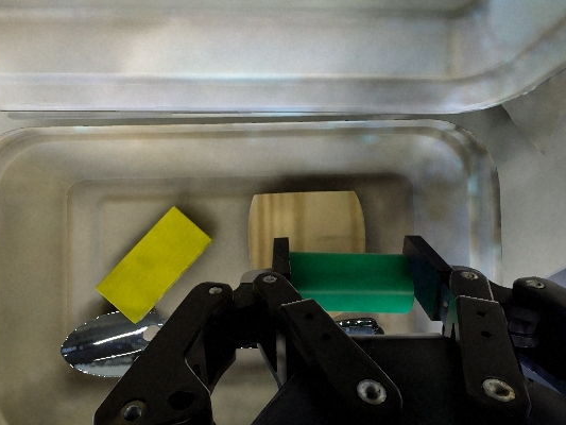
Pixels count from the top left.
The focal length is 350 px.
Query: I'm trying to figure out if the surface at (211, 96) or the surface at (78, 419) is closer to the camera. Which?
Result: surface at (211, 96)
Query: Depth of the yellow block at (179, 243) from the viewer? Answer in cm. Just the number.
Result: 18.6
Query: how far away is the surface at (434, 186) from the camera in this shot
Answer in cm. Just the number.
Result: 19.1
